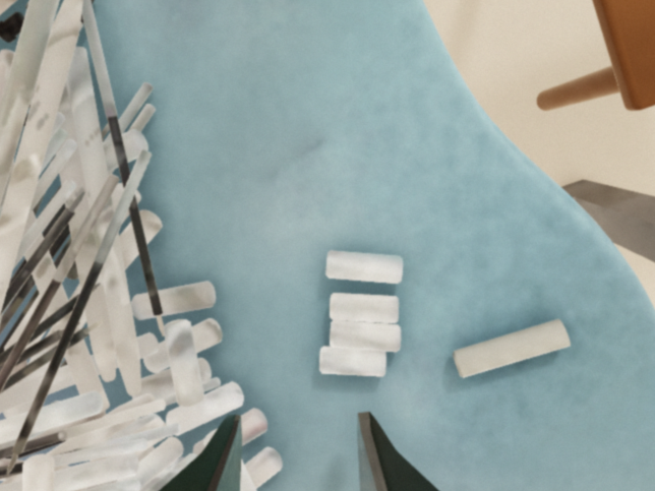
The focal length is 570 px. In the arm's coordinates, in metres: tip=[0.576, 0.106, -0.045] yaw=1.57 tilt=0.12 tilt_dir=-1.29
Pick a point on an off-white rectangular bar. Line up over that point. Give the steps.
Off-white rectangular bar: pixel (558, 336)
Spot straight below the gripper: (310, 407)
Error right in the image ≈ 0.091 m
Error up in the image ≈ 0.038 m
Image right, in the arm's axes = (cos(yaw), sin(yaw)) = (cos(1.57), sin(1.57)) = (0.001, 1.000)
Image up, in the arm's axes = (-sin(yaw), cos(yaw)) = (-1.000, 0.001)
Move = error right * image right + error up * image up = 0.091 * (0.001, 1.000) + 0.038 * (-1.000, 0.001) = (-0.038, 0.091) m
Goal = tip + move = (0.576, 0.106) + (-0.038, 0.091) = (0.538, 0.197) m
Length of the move = sqrt((-0.038)^2 + 0.091^2) = 0.099 m
Lined up to begin with (within 0.02 m)? 0.099 >= 0.02, so no
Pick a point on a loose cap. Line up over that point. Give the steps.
Loose cap: pixel (345, 366)
Spot straight below the gripper: (310, 407)
Error right in the image ≈ 0.015 m
Error up in the image ≈ 0.023 m
Image right, in the arm's axes = (cos(yaw), sin(yaw)) = (cos(1.57), sin(1.57)) = (0.001, 1.000)
Image up, in the arm's axes = (-sin(yaw), cos(yaw)) = (-1.000, 0.001)
Move = error right * image right + error up * image up = 0.015 * (0.001, 1.000) + 0.023 * (-1.000, 0.001) = (-0.023, 0.015) m
Goal = tip + move = (0.576, 0.106) + (-0.023, 0.015) = (0.553, 0.121) m
Length of the move = sqrt((-0.023)^2 + 0.015^2) = 0.027 m
Lined up to begin with (within 0.02 m)? 0.027 >= 0.02, so no
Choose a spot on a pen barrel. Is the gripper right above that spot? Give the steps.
Pen barrel: pixel (7, 255)
Spot straight below the gripper: (310, 407)
Error right in the image ≈ -0.103 m
Error up in the image ≈ 0.068 m
Image right, in the arm's axes = (cos(yaw), sin(yaw)) = (cos(1.57), sin(1.57)) = (0.001, 1.000)
Image up, in the arm's axes = (-sin(yaw), cos(yaw)) = (-1.000, 0.001)
Move = error right * image right + error up * image up = -0.103 * (0.001, 1.000) + 0.068 * (-1.000, 0.001) = (-0.068, -0.103) m
Goal = tip + move = (0.576, 0.106) + (-0.068, -0.103) = (0.508, 0.003) m
Length of the move = sqrt((-0.068)^2 + (-0.103)^2) = 0.123 m
Lined up (within 0.02 m)? 0.123 >= 0.02, so no
